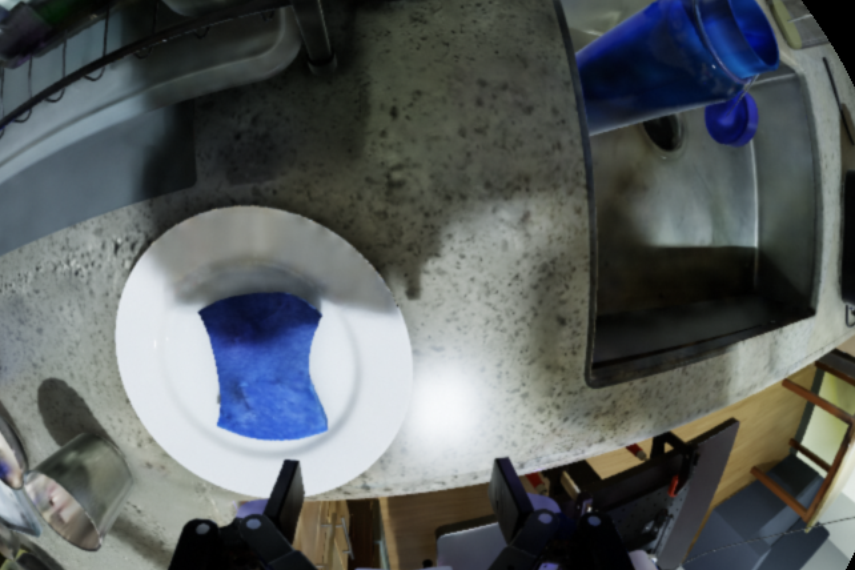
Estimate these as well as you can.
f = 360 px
Does the blue water bottle at (647, 49) appear on the left or right relative to the tool tip?
(A) right
(B) left
A
Gripper-frame vertical error to the blue water bottle at (647, 49)?
(A) 0.26 m down
(B) 0.26 m up
B
Measure the gap from the fingertips to the blue sponge at (249, 353).
(A) 0.25 m
(B) 0.12 m
B
The spot at (245, 252), left or right of the fingertips, and how much?
(A) 0.09 m to the right
(B) 0.09 m to the left
B
Distance from the end of the fingers to the spot at (290, 334), please.
(A) 0.10 m
(B) 0.17 m
(C) 0.06 m
A
Tell me which way, left or right, the TCP should go for the spot at (93, 167).
(A) right
(B) left
B
Ignoring left-right and up-down, how far ahead of the fingers along the gripper's axis is the blue water bottle at (647, 49)?
(A) 0.06 m
(B) 0.13 m
A
For the gripper to line up with the spot at (93, 167), what vertical move in the end effector's frame is needed?
(A) 0.17 m down
(B) 0.17 m up
B
